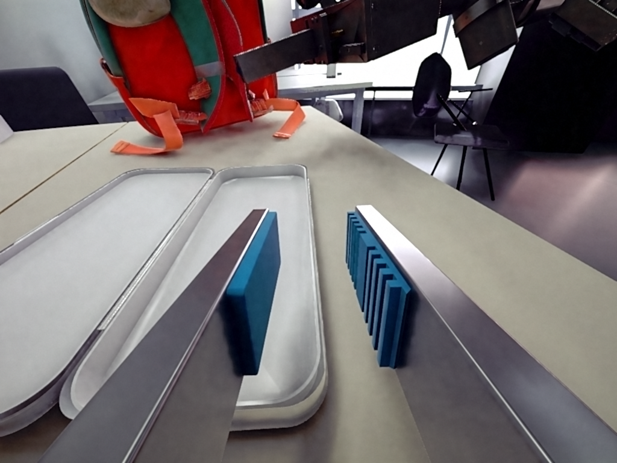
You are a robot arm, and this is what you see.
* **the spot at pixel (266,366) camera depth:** 9 cm.
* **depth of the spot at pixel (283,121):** 44 cm.
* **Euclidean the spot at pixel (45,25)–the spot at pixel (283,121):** 120 cm.
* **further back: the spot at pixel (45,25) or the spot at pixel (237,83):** The spot at pixel (45,25).
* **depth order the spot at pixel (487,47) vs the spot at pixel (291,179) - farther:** The spot at pixel (487,47).
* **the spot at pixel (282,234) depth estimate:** 16 cm.
